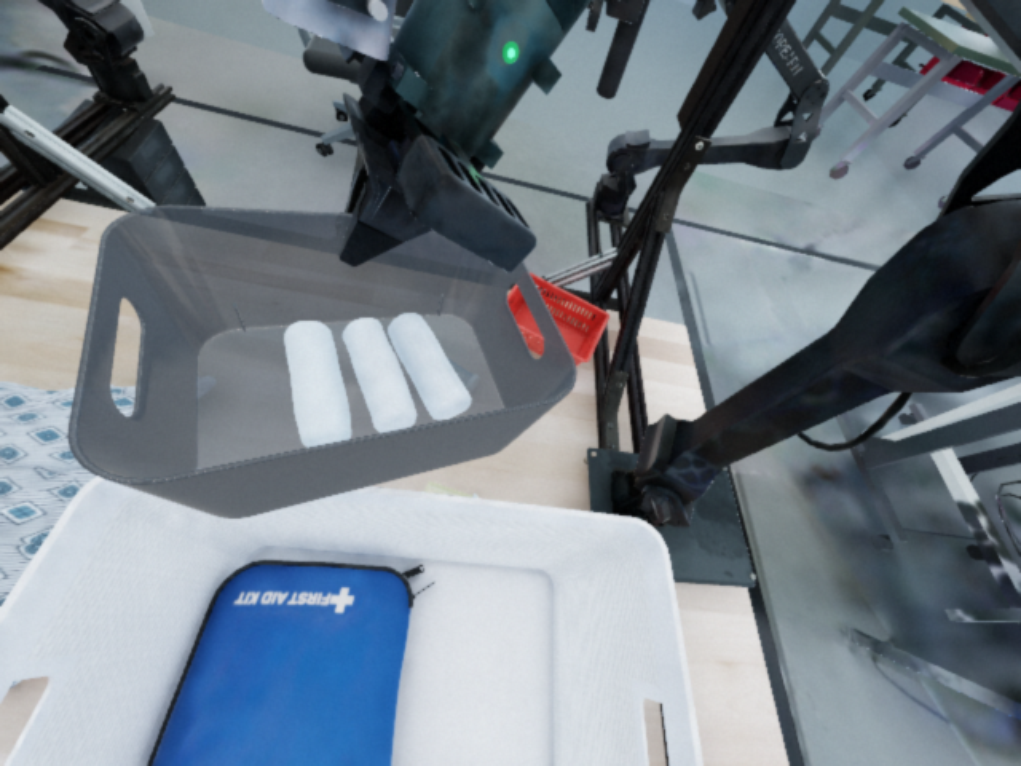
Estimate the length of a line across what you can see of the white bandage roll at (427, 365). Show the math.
Real size ≈ 2.6 cm
Opposite edges: (410, 375), (445, 355)
Size in pixels = √((445 − 410)² + (375 − 355)²) = 40 px
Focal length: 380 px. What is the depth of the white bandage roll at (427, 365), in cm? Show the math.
Depth = focal length × real size ÷ size in pixels = 380 × 2.6 ÷ 40 = 24.7 cm
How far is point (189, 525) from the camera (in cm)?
29.5
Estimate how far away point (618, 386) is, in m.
0.533
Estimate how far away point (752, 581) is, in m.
0.467
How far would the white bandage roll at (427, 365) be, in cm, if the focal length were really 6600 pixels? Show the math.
Depth = focal length × real size ÷ size in pixels = 6600 × 2.6 ÷ 40 = 429.0 cm
